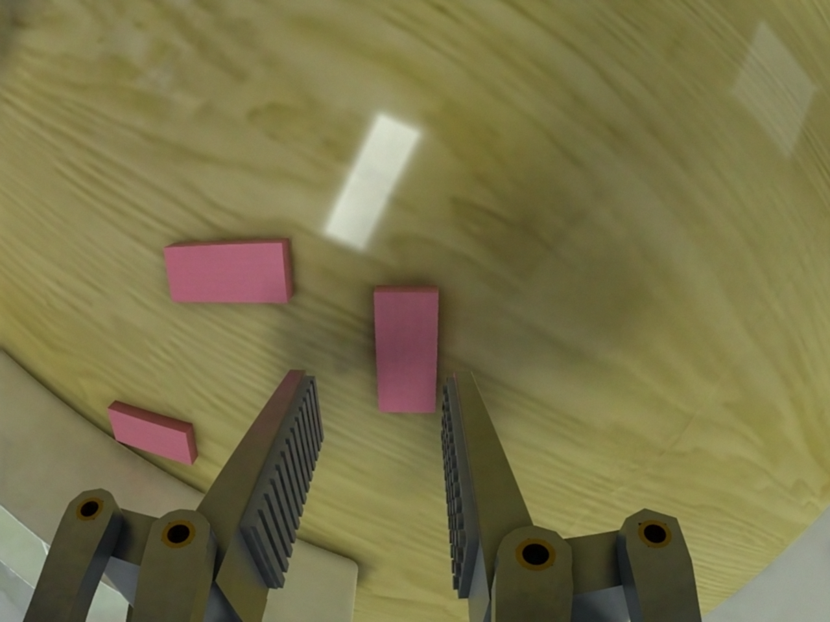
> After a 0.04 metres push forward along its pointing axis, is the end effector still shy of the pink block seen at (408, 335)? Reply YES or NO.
NO.
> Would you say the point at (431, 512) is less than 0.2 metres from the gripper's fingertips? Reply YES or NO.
YES.
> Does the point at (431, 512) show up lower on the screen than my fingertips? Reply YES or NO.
YES.
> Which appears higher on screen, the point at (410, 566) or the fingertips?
The fingertips.
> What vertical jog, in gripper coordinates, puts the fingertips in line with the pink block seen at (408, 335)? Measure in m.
0.011 metres up.
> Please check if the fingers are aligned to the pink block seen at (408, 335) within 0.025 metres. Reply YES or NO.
YES.
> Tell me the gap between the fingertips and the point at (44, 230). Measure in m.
0.166 metres.
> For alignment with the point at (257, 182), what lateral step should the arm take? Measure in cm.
4.1 centimetres to the left.
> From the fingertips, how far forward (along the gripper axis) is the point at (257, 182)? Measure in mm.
34 millimetres.
